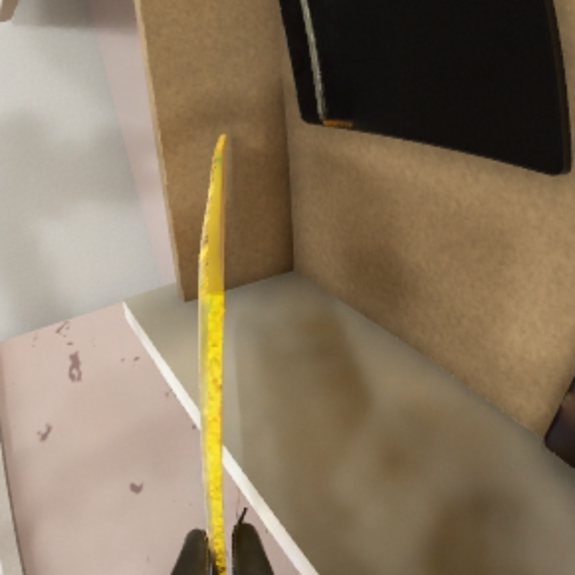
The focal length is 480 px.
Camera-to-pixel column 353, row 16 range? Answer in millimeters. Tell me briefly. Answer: I'd estimate 189 mm.
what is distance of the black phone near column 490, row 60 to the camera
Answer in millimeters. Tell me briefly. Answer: About 145 mm from the camera.
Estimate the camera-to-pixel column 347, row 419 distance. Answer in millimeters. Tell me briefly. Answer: The depth is 196 mm.
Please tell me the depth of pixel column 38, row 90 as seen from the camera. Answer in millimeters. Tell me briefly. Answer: Pixel column 38, row 90 sits about 558 mm away.
